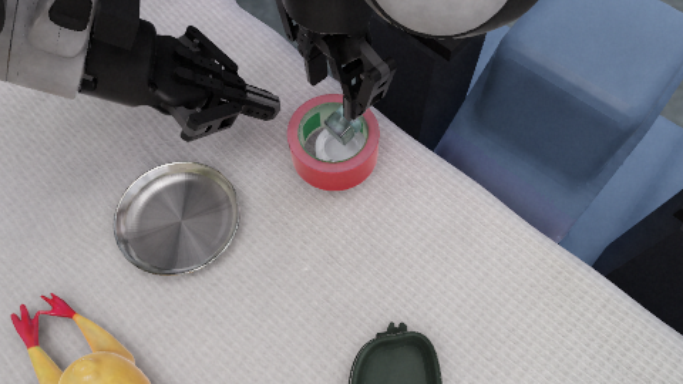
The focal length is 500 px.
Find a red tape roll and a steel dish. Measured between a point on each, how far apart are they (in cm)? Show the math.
Red tape roll: pixel (298, 137), depth: about 55.8 cm
Steel dish: pixel (185, 214), depth: about 56.8 cm
Difference across the image: about 15.4 cm
Depth difference = 56.8 - 55.8 = 1.0 cm
Total distance = sqrt(difference across the image^2 + depth difference^2) = sqrt(15.4^2 + 1.0^2) = 15.4 cm
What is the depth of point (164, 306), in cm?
53.3
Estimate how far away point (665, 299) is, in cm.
69.7
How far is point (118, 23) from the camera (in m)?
0.354
